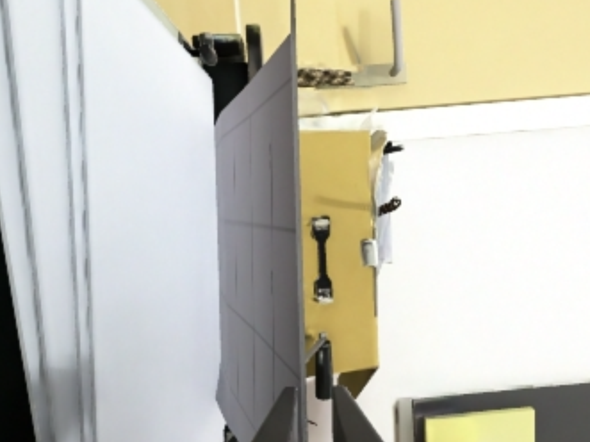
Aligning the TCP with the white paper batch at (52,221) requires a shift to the left.
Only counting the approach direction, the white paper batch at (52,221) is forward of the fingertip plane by 1.8 inches.
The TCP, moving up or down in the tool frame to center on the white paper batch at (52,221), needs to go 1.4 inches up.
